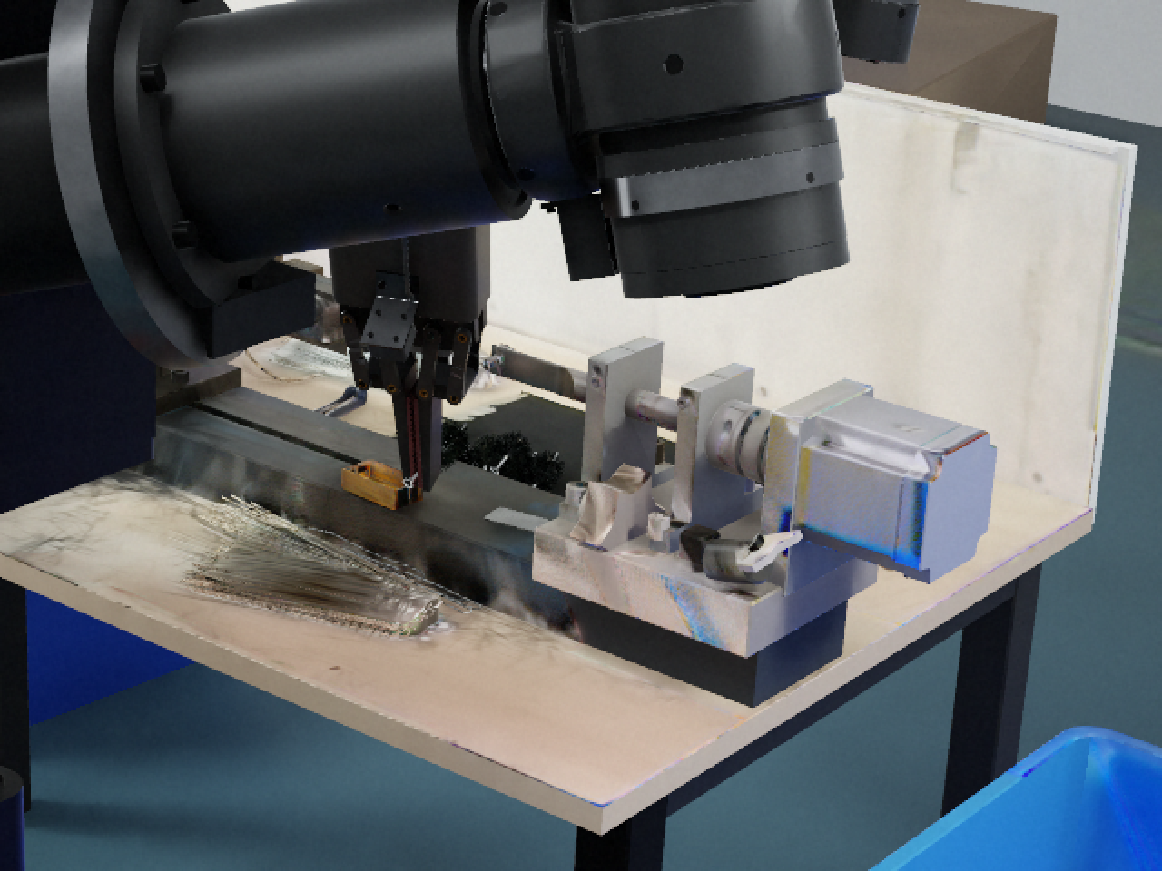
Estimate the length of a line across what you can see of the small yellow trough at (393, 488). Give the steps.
Actual size: about 5.9 cm
Opposite edges: (344, 468), (421, 500)
Size in pixels = sqrt((421 - 344)^2 + (500 - 468)^2) = 83 px
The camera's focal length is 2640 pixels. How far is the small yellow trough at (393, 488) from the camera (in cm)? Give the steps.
Depth = focal length * actual size / size in pixels = 2640 * 5.9 / 83 = 187.7 cm
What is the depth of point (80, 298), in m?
1.10
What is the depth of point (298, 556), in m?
1.74
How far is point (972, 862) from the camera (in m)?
1.71
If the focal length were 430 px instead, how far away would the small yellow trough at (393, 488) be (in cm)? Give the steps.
Depth = focal length * actual size / size in pixels = 430 * 5.9 / 83 = 30.6 cm
